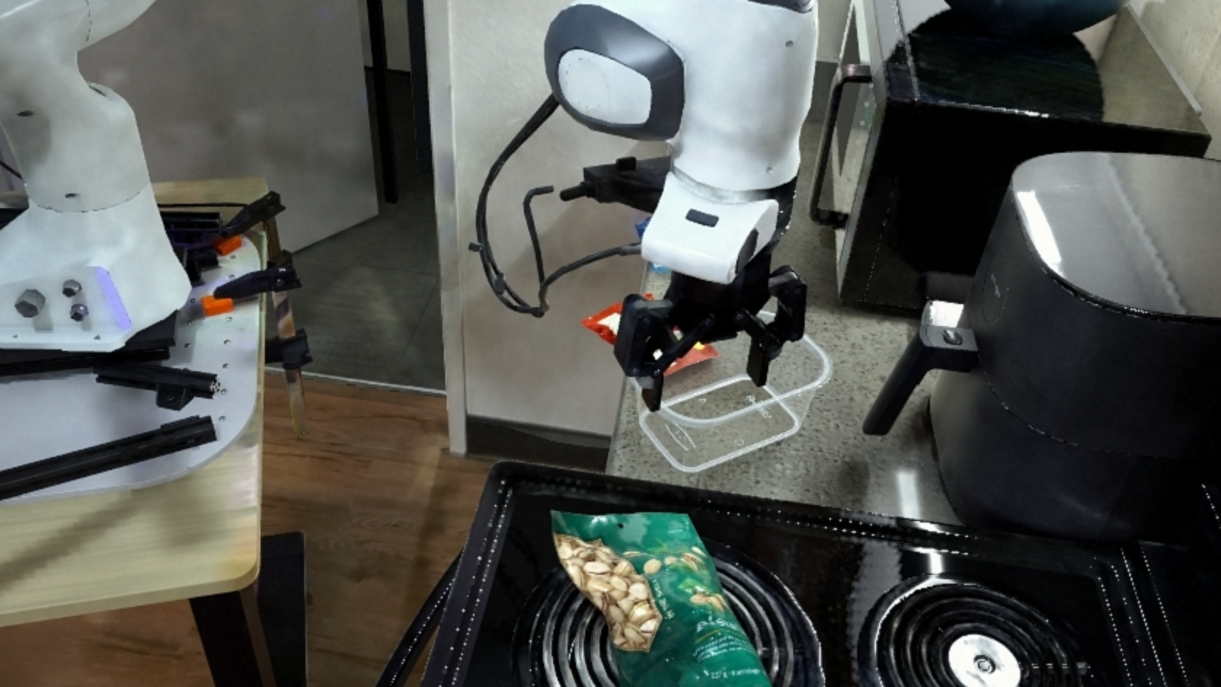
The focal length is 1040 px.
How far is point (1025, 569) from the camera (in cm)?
87.3
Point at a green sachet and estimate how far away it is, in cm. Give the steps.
Pixel: (689, 619)
Edge pixels: (611, 640), (721, 586)
Span in the image = sqrt((721 - 611)^2 + (640 - 586)^2) = 123 px
Real span: about 9.3 cm
Depth = focal length * real span / span in the image = 1040 * 9.3 / 123 = 78.6 cm
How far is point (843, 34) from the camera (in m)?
1.538
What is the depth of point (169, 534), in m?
0.943
